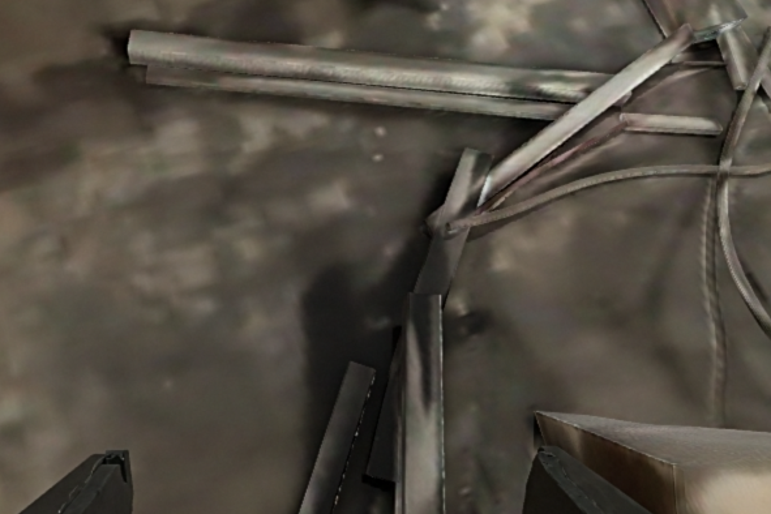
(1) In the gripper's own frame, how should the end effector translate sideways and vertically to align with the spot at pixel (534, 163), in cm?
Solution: 14.0cm to the right, 6.7cm down
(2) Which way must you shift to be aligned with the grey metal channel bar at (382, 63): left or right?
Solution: right
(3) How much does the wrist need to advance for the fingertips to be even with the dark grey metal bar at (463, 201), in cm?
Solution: 29.3cm
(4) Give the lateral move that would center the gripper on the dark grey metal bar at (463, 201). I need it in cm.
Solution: 8.9cm to the right
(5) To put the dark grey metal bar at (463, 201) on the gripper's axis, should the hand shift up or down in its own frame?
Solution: down
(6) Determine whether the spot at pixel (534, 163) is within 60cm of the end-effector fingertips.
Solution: yes
